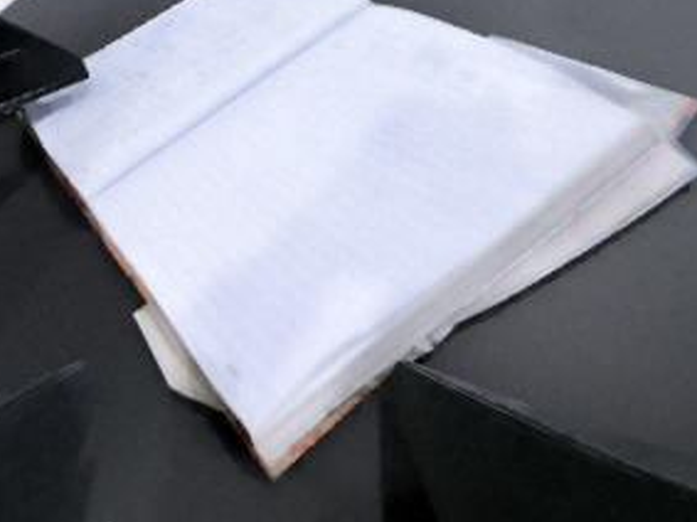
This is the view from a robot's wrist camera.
(1) The surface at column 161, row 395 — depth? Measure in millimetres. Reply in plain English.
Solution: The surface at column 161, row 395 sits 119 millimetres from the camera.
(2) How long would a straight line from the surface at column 417, row 171 to the open white notebook @ column 447, row 183 be? Measure in millimetres. Reply in plain English.
Solution: A straight line from the surface at column 417, row 171 to the open white notebook @ column 447, row 183 would be 12 millimetres long.
(3) How do the open white notebook @ column 447, row 183 and the surface at column 48, row 483 compare, which is closer to the camera? Reply in plain English.
Solution: Of the open white notebook @ column 447, row 183 and the surface at column 48, row 483, the shallower in depth is the surface at column 48, row 483.
(4) Range to the surface at column 570, row 249? Measure in millimetres. Reply in plain English.
Solution: The surface at column 570, row 249 lies at roughly 148 millimetres from the camera.
(5) what is distance of the surface at column 597, row 488 to the camera
Measure in millimetres. Reply in plain English.
Solution: The scene depth at the surface at column 597, row 488 is 61 millimetres.
(6) I need to know which is nearer the camera, the surface at column 538, row 217 or the surface at column 60, row 148. Reply in plain English.
Solution: Looking at the surface at column 538, row 217 and the surface at column 60, row 148, the camera sits closer to the surface at column 538, row 217.
(7) What is the distance between the camera and the surface at column 417, row 171? Measure in millimetres. Reply in plain English.
Solution: The surface at column 417, row 171 has a depth from the camera of 161 millimetres.
(8) How much is the distance from the surface at column 570, row 249 to the surface at column 597, row 488? Measure in millimetres. Reply in plain English.
Solution: The distance of the surface at column 570, row 249 from the surface at column 597, row 488 is about 99 millimetres.
